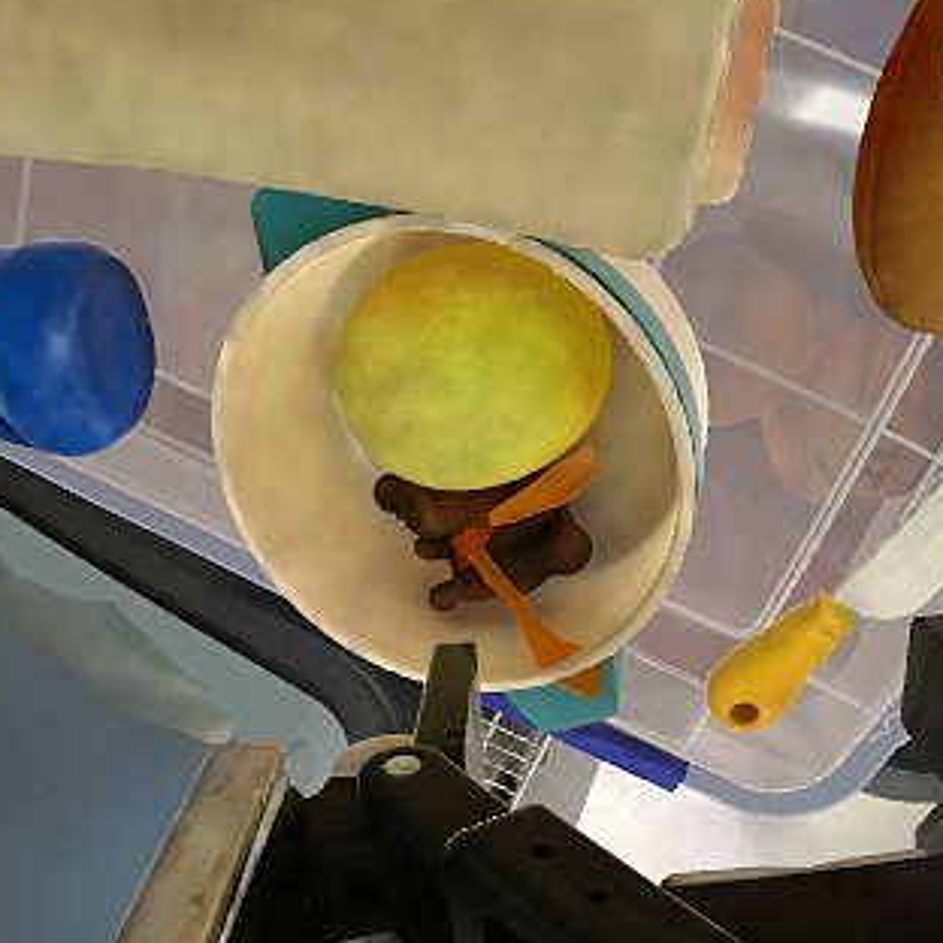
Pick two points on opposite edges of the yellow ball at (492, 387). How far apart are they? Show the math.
Actual size ≈ 6.0 cm
Opposite edges: (381, 276), (558, 454)
Apparent size = √((558 - 381)² + (454 - 276)²) = 251 px
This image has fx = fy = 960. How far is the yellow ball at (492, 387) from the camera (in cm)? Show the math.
Depth = focal length × actual size / apparent size = 960 × 6.0 / 251 = 22.9 cm
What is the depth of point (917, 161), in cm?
17.3
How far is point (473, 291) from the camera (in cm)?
20.8
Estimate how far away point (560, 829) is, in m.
0.10
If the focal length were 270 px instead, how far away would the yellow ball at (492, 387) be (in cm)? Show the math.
Depth = focal length × actual size / apparent size = 270 × 6.0 / 251 = 6.5 cm
